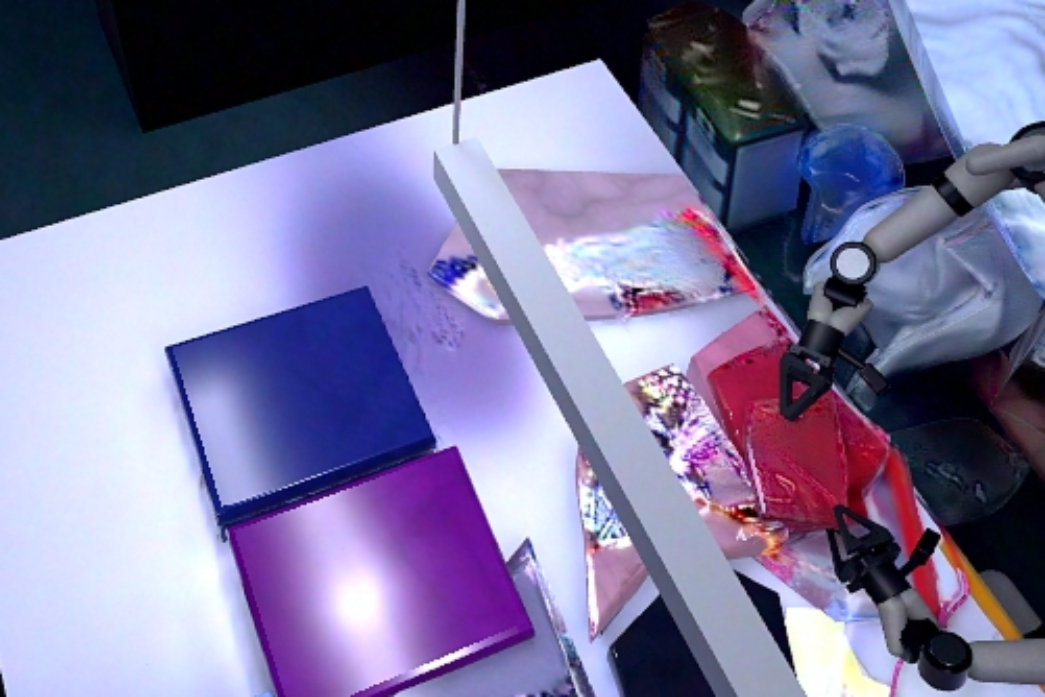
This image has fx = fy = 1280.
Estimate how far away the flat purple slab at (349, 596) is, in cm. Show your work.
Actual size ≈ 36.9 cm
Edge pixels: (256, 635), (493, 536)
Apparent size = √((493 − 256)² + (635 − 536)²) = 257 px
Distance = focal length × actual size ÷ apparent size = 1280 × 36.9 ÷ 257 = 183.8 cm
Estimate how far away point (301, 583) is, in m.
1.855
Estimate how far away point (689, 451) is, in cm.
199.3
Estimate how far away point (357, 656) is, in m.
1.775
